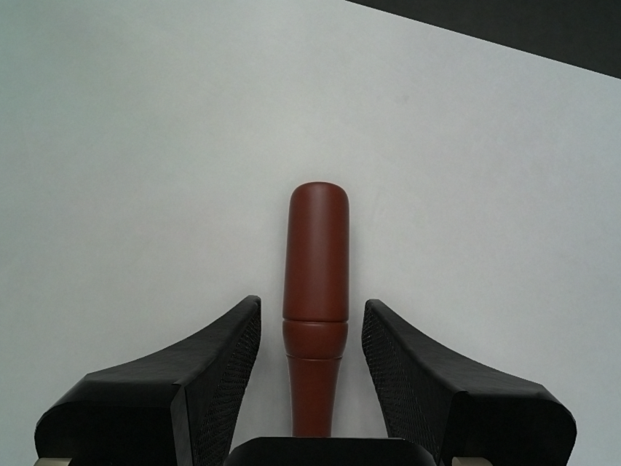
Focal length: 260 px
The Euclidean distance from the surface at (569, 160) to the reddish-brown pestle near (321, 295) measures 19cm.
The reddish-brown pestle near (321, 295) and the surface at (102, 64) differ in depth, and the closer of them is the reddish-brown pestle near (321, 295).
The estimated depth of the surface at (569, 160) from the camera is 16cm.
The range from the camera to the surface at (501, 196) is 16cm.
From where the picture was taken, the surface at (460, 327) is about 14cm away.
From where the picture was taken, the surface at (395, 169) is about 16cm away.
The distance between the lens and the surface at (212, 77) is 18cm.
The direct distance between the surface at (212, 77) and the surface at (501, 196) works out to 20cm.
